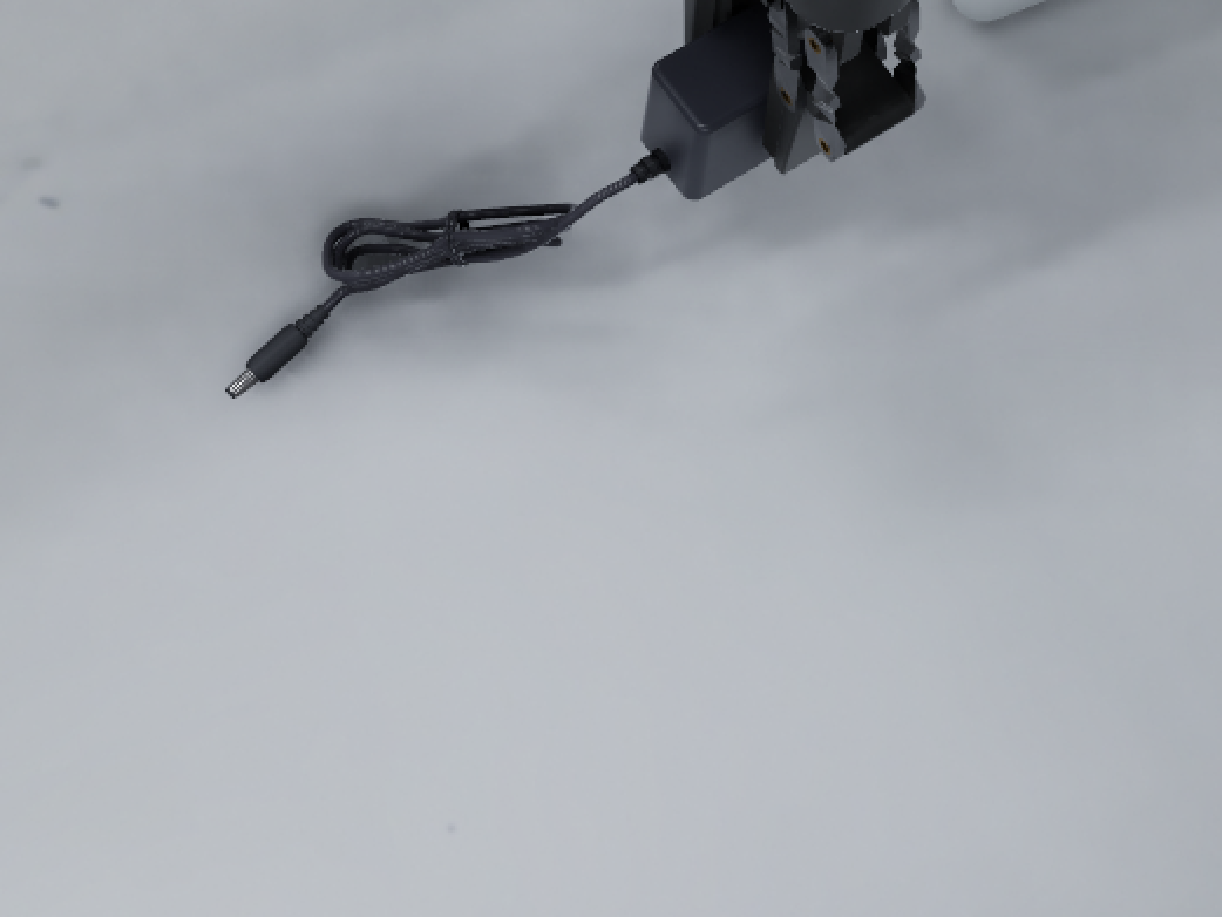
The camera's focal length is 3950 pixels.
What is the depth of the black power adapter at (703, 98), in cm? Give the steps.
Real size ~ 3.8 cm
Edge pixels: (647, 96), (766, 101)
Apparent size = sqrt((766 - 647)**2 + (101 - 96)**2) = 119 px
Depth = focal length * real size / apparent size = 3950 * 3.8 / 119 = 126.1 cm
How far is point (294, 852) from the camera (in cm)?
119.8
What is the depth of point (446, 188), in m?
1.291
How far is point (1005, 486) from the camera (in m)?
1.254
